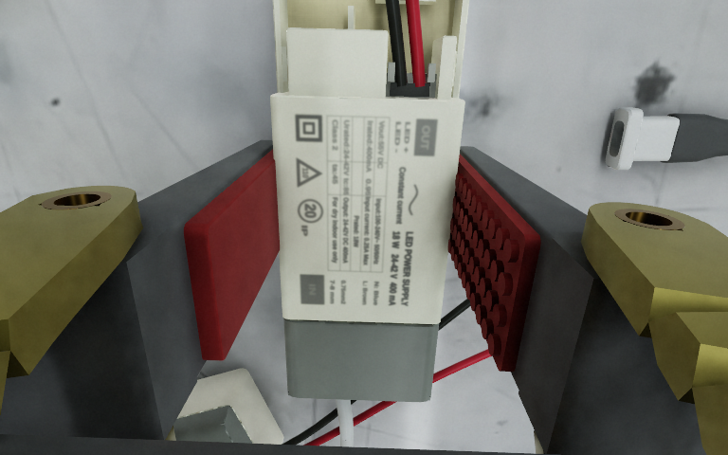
Report the point-to-point distance between the white module seen at (373, 262) and the cable connector seen at (669, 137). Answer in cm. Round it.
=> 9 centimetres
Length of the straight line joining the point at (271, 47) and the point at (494, 121)? Answer in cm. Round it.
=> 7 centimetres
What's the camera's distance to the white module seen at (373, 262)? Answer in cm. Round it.
=> 10 centimetres
Is the point at (494, 121) more distant from the camera than 7 centimetres?
=> yep
Find the distance between the cable connector seen at (669, 137) and the camera. Answer in cm. Round it.
=> 12 centimetres
